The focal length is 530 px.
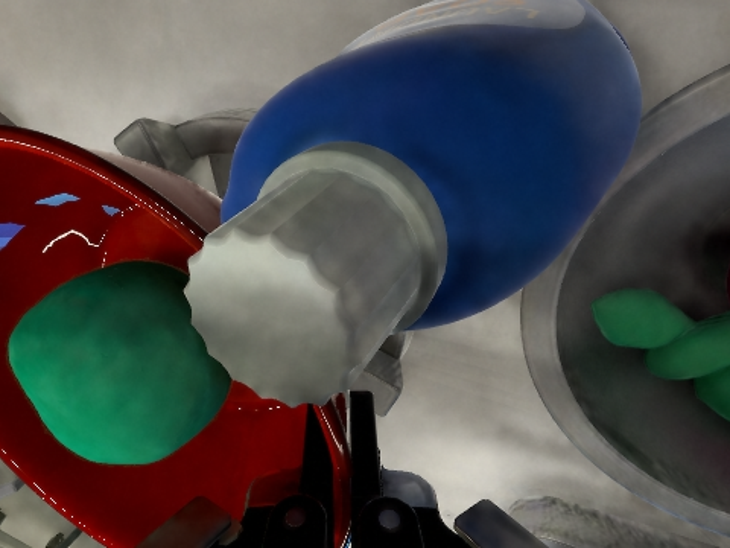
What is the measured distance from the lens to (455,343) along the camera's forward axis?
197mm

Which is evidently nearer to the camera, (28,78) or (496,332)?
(496,332)

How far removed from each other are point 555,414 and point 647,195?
0.275 feet

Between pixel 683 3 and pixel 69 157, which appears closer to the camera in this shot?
pixel 69 157

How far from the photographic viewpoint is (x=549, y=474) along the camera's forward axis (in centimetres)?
20.8

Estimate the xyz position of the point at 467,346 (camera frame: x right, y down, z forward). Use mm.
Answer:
(38, 27, 196)

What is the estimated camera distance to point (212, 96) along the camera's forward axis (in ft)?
0.619

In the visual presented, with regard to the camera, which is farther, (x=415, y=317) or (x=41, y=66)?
(x=41, y=66)

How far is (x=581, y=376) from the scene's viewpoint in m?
0.197

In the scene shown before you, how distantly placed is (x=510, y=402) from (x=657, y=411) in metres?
0.060

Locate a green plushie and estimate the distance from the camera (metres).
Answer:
[126,373], 0.137 metres

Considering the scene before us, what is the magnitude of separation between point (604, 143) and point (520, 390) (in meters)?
0.134

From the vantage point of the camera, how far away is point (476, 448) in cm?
21.7

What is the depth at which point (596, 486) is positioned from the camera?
0.202 metres

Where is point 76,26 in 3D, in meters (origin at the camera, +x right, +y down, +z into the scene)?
(-0.111, -0.095, 0.198)

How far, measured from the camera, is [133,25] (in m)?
0.188

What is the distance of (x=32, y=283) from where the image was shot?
0.608ft

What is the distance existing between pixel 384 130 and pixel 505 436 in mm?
175
